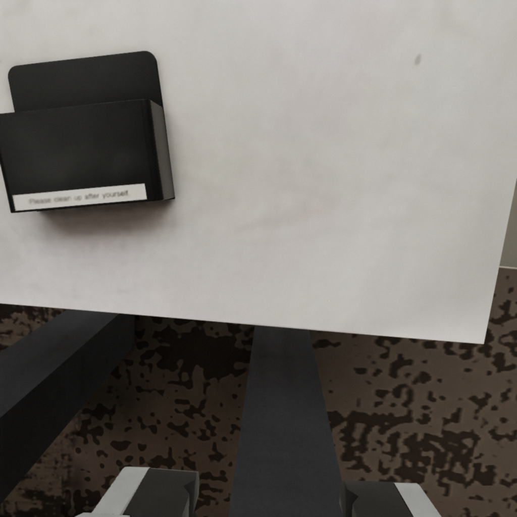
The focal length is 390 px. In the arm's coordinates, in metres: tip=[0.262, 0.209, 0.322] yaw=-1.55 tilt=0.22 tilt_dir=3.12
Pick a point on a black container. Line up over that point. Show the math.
Black container: at (68, 108)
Where the gripper would land: (273, 254)
Error right in the picture ~ -0.155 m
Error up in the picture ~ 0.107 m
Picture right, in the arm's axes = (cos(yaw), sin(yaw)) = (cos(-1.55), sin(-1.55)) = (0.021, -1.000)
Picture up, in the arm's axes = (-sin(yaw), cos(yaw)) = (1.000, 0.021)
Move = error right * picture right + error up * picture up = -0.155 * (0.021, -1.000) + 0.107 * (1.000, 0.021) = (0.104, 0.157) m
Goal = tip + move = (0.262, 0.209) + (0.104, 0.157) = (0.366, 0.366) m
Length of the move = sqrt(0.104**2 + 0.157**2) = 0.188 m
Lined up before moving (within 0.02 m)? 0.188 >= 0.02, so no
